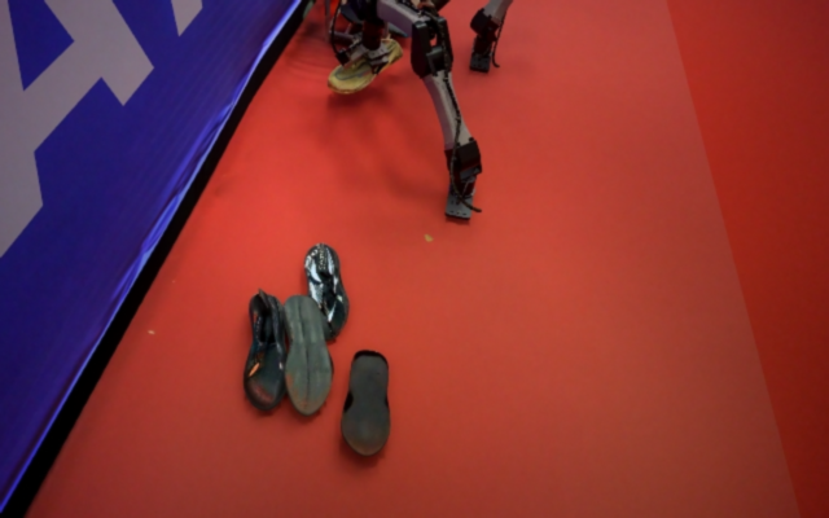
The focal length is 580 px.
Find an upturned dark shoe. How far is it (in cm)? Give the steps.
Position in the image: (372, 430)
Opposite edges: (365, 349), (365, 457)
Apparent span = 457 - 349 = 108 px
True span: about 22.6 cm
Distance from the camera = focal length * true span / apparent span = 580 * 22.6 / 108 = 121.4 cm
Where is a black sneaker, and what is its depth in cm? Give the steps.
Position in the image: (270, 360)
Opposite edges: (250, 348), (286, 349)
Apparent span = sqrt((286 - 250)^2 + (349 - 348)^2) = 36 px
True span: about 7.4 cm
Distance from the camera = focal length * true span / apparent span = 580 * 7.4 / 36 = 119.2 cm
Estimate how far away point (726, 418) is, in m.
1.280
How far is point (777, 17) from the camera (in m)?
2.573
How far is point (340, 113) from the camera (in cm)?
179.3
